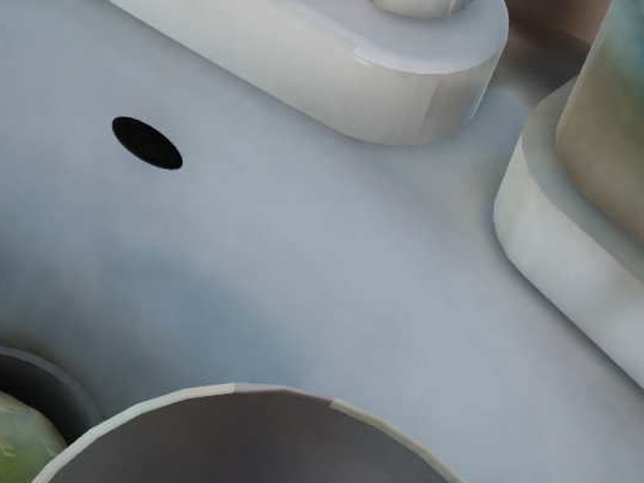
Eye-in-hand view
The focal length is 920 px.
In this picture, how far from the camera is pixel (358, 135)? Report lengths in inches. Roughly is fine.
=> 10 in
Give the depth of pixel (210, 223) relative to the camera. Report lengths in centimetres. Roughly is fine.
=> 29 cm
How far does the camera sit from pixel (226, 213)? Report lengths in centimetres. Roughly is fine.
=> 28 cm
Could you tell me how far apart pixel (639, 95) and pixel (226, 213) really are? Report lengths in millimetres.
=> 130 mm
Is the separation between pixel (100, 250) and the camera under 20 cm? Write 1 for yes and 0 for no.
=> 0
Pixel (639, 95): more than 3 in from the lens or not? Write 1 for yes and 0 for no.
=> 1
